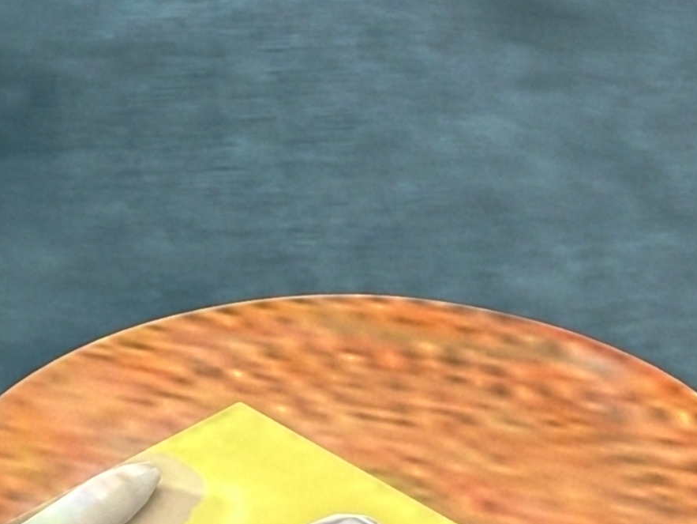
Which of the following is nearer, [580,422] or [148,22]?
[580,422]

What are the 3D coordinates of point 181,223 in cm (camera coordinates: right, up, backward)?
(-3.4, 0.8, -74.6)

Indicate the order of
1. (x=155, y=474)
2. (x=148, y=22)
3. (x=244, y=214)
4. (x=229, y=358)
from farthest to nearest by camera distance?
(x=148, y=22), (x=244, y=214), (x=229, y=358), (x=155, y=474)

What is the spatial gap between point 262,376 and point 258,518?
0.05 metres

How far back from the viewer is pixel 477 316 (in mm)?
708

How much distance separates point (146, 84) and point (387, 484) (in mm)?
152

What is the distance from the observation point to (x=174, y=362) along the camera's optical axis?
0.70 metres

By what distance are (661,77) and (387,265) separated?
0.09 m

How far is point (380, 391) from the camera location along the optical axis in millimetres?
689

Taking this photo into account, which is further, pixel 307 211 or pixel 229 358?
pixel 307 211

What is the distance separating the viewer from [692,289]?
0.73m

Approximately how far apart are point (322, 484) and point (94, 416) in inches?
1.96

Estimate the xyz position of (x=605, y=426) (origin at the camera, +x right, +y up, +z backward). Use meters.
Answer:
(0.047, -0.030, -0.681)

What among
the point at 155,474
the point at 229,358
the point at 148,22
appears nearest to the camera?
the point at 155,474

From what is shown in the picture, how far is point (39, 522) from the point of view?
0.64m

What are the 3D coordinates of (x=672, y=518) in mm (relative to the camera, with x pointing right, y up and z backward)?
(58, -46, -659)

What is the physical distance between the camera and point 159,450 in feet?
2.19

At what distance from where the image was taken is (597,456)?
67.4 cm

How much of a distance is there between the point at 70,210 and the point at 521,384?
0.367 ft

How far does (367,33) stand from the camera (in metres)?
0.80

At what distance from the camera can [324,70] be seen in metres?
0.79

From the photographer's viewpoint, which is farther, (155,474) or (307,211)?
(307,211)

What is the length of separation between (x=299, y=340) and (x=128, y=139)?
3.45 inches
